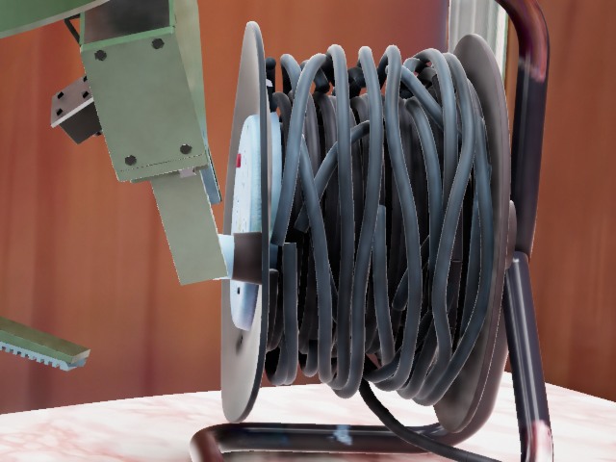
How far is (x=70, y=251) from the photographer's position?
142.9cm

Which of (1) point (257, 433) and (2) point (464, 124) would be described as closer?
(2) point (464, 124)

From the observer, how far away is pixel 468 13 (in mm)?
1577

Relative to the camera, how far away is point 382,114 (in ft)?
3.433

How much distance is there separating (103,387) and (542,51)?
498 millimetres

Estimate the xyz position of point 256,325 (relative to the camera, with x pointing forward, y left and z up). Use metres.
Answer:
(1.054, 0.028, -0.051)

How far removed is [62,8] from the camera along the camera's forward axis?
0.526 m

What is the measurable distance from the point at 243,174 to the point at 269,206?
3.23 inches

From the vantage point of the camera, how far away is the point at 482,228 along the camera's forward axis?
40.41 inches

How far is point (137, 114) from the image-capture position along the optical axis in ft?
2.861

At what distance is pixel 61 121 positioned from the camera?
0.945 metres

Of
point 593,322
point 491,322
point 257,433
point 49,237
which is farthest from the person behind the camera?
point 593,322

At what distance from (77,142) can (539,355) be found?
305 mm

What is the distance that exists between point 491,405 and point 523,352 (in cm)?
13.2

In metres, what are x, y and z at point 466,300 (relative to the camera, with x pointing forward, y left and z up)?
(1.040, -0.084, -0.037)

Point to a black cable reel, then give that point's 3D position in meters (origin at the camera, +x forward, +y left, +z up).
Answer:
[333,270], at (1.049, -0.014, -0.021)

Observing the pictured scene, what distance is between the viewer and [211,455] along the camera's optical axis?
45.07 inches

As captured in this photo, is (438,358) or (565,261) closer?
(438,358)
